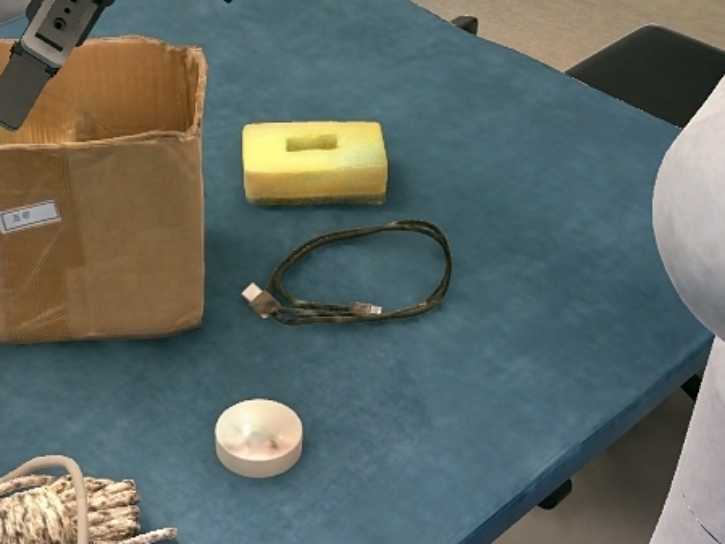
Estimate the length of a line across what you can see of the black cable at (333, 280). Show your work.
Real size ≈ 15.3 cm
Endpoints: (242, 296), (451, 260)
Size in the image = √((451 - 242)² + (296 - 260)²) = 212 px
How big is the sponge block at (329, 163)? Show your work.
Real size ≈ 11.0 cm
Endpoints: (244, 163), (387, 163)
Size in the image = 387 - 244 = 143 px
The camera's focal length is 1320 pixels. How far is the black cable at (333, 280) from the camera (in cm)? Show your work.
Distance from the camera = focal length × real size / size in the image = 1320 × 15.3 / 212 = 95.3 cm
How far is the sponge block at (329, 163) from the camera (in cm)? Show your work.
Distance from the camera = focal length × real size / size in the image = 1320 × 11.0 / 143 = 101.5 cm
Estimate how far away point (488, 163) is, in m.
1.088
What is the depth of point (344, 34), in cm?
125.0
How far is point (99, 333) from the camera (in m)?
0.888
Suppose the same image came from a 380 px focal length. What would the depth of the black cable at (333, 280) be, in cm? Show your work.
Distance from the camera = focal length × real size / size in the image = 380 × 15.3 / 212 = 27.4 cm
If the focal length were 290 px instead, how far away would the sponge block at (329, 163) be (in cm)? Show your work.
Distance from the camera = focal length × real size / size in the image = 290 × 11.0 / 143 = 22.3 cm
